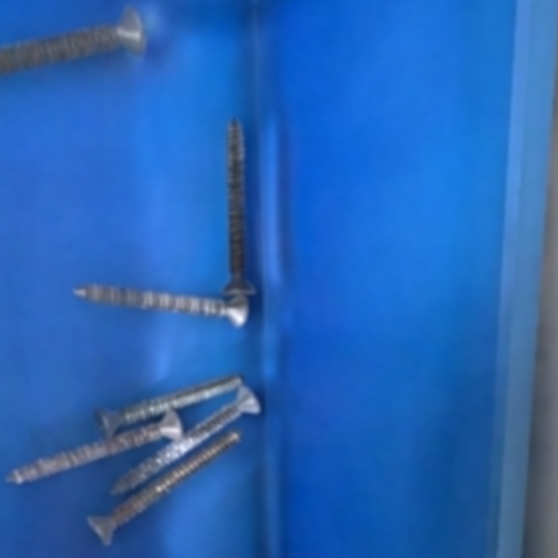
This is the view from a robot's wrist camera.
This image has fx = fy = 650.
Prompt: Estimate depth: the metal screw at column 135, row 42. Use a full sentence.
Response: The z-distance from the camera to the metal screw at column 135, row 42 is 10.1 cm.

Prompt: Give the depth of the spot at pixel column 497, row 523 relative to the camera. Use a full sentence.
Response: The spot at pixel column 497, row 523 has a depth from the camera of 7.8 cm.

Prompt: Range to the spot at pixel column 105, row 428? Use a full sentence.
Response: The depth of the spot at pixel column 105, row 428 is 9.8 cm.

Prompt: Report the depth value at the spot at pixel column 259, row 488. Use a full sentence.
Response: The estimated depth of the spot at pixel column 259, row 488 from the camera is 11.9 cm.

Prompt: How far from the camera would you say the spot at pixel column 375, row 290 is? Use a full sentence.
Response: The estimated depth of the spot at pixel column 375, row 290 from the camera is 9.4 cm.

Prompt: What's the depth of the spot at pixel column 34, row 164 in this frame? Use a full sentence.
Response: Looking through the camera, the spot at pixel column 34, row 164 is about 9.8 cm away.

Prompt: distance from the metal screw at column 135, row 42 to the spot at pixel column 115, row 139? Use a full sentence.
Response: The distance of the metal screw at column 135, row 42 from the spot at pixel column 115, row 139 is about 1.4 cm.

